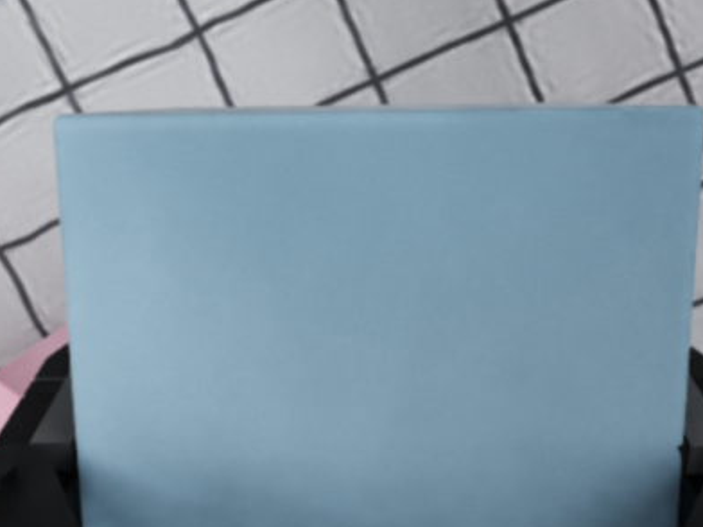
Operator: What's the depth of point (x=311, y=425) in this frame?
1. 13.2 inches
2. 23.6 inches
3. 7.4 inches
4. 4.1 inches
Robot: 4. 4.1 inches
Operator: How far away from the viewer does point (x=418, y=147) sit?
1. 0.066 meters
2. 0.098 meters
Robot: 2. 0.098 meters
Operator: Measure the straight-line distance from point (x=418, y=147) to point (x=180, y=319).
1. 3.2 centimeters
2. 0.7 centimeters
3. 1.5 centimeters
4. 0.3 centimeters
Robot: 1. 3.2 centimeters
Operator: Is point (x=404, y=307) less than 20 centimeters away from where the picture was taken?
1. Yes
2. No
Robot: 1. Yes
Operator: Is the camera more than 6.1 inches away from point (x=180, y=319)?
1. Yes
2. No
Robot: 2. No
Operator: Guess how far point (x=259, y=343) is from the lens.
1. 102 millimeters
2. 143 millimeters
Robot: 1. 102 millimeters
